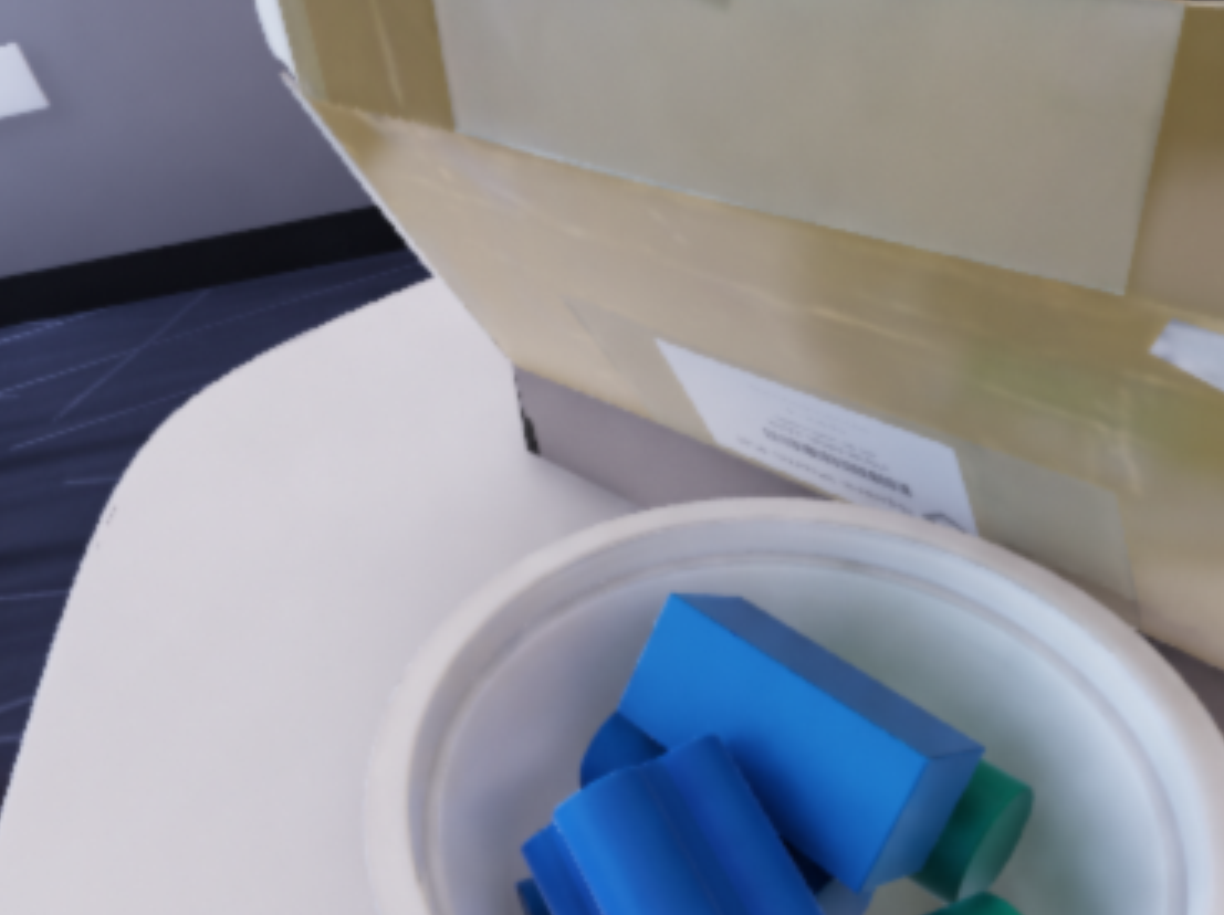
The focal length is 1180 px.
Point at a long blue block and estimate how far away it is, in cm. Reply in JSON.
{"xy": [850, 813], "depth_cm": 21.3}
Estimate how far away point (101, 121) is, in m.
2.050
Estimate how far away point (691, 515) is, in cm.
27.7
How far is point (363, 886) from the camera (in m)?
0.278
